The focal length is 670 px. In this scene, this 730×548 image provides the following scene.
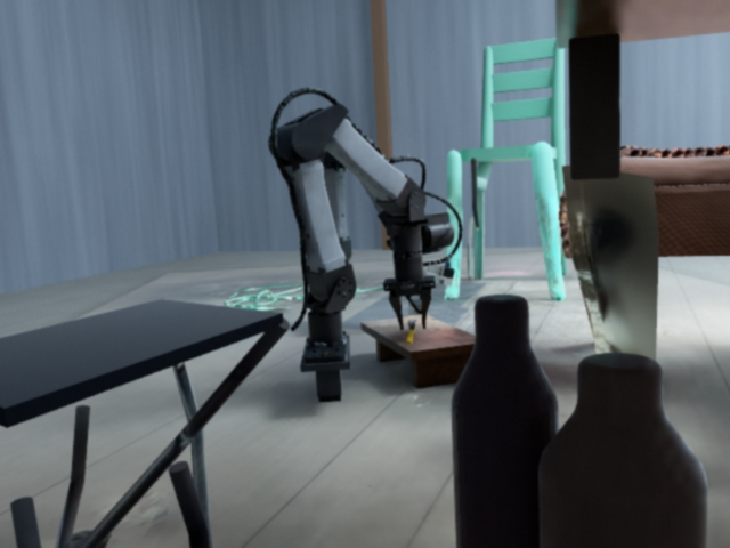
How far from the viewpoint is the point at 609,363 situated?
1.325 feet

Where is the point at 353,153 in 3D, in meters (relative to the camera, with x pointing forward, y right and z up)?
(1.198, -0.021, 0.215)

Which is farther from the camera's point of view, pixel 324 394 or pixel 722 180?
pixel 324 394

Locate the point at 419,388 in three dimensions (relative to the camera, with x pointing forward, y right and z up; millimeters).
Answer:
(1268, 103, -217)

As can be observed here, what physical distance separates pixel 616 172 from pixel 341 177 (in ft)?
3.411

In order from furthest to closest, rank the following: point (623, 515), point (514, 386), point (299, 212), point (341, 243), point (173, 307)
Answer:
point (341, 243) > point (299, 212) > point (173, 307) > point (514, 386) > point (623, 515)

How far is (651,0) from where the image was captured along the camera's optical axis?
660mm

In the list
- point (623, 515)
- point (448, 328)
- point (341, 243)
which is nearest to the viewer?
point (623, 515)

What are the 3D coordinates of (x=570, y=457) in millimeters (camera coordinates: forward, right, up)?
(401, 124, -110)

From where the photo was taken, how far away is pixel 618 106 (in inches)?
32.05

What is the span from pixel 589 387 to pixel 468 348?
0.859 m

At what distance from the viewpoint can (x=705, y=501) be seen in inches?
15.34

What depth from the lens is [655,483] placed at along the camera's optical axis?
1.229 ft

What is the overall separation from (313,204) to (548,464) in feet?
2.664

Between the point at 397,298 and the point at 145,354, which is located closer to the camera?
the point at 145,354

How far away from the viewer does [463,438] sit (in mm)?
475

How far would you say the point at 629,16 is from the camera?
723mm

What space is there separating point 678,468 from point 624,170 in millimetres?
646

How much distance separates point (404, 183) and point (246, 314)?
0.657 m

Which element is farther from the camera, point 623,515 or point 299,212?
point 299,212

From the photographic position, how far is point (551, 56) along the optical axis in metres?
2.498

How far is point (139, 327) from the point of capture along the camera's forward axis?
0.628 metres

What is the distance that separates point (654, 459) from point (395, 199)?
0.910 meters
